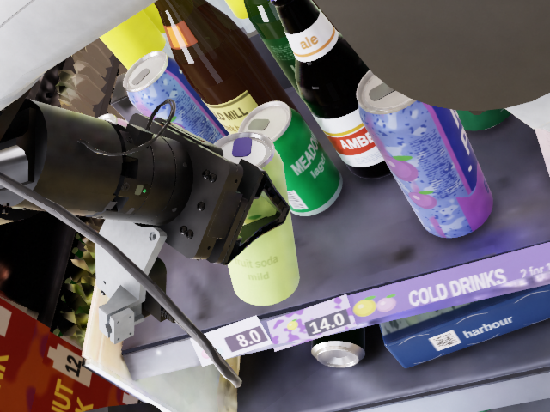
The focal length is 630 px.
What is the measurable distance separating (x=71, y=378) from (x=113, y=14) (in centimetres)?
177.0

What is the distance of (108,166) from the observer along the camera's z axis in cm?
34.2

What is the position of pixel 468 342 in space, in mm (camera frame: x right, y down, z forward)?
(222, 157, 726)

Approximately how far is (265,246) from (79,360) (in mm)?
1553

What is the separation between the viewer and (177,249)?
395 millimetres

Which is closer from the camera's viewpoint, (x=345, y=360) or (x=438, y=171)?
(x=438, y=171)

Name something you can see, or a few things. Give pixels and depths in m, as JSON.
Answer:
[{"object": "tall purple can", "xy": [462, 193], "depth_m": 0.508}]

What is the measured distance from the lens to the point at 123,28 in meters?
0.823

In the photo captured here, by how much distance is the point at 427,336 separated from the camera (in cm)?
70.7

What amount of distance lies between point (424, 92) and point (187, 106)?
1.681ft

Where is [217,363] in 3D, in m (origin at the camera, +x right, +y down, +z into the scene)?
(-0.026, 0.072, 0.288)

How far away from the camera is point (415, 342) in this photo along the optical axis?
712 mm

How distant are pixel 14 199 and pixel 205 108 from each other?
1.257ft

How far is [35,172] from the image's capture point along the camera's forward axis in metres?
0.315

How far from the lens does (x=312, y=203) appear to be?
0.632 meters

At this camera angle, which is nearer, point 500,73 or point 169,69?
point 500,73

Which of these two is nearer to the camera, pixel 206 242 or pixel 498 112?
pixel 206 242

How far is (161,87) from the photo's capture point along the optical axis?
64.4 cm
